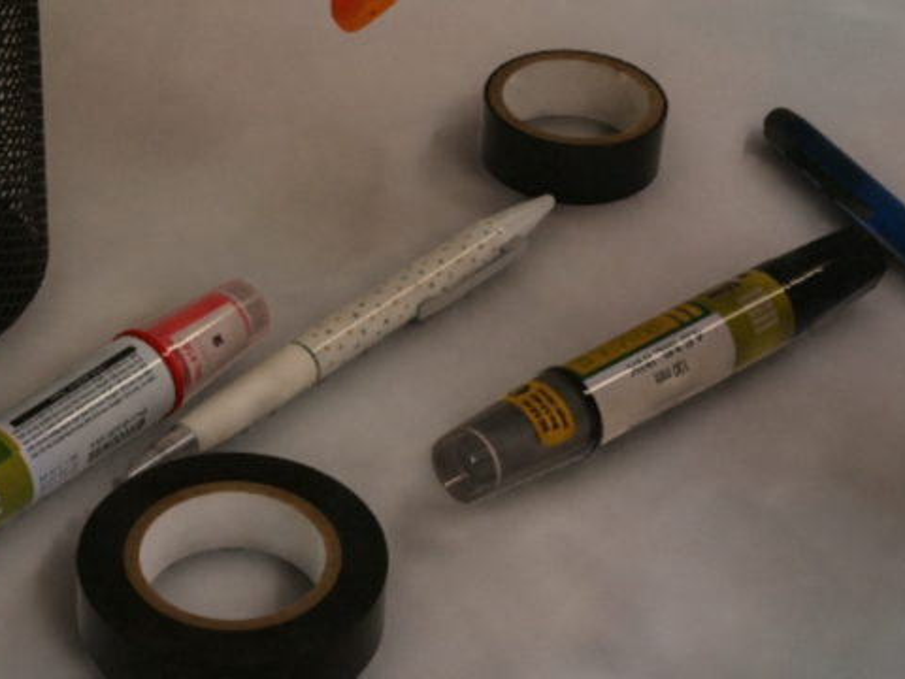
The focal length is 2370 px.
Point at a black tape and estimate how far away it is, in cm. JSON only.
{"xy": [204, 519], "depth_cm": 48.5}
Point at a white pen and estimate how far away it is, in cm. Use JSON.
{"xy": [330, 340], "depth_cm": 53.3}
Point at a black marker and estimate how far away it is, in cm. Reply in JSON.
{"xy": [736, 312], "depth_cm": 53.2}
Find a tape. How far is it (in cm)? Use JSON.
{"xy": [634, 93], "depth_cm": 61.4}
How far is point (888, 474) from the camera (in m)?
0.519
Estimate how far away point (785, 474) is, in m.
0.518
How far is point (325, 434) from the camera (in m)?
0.523
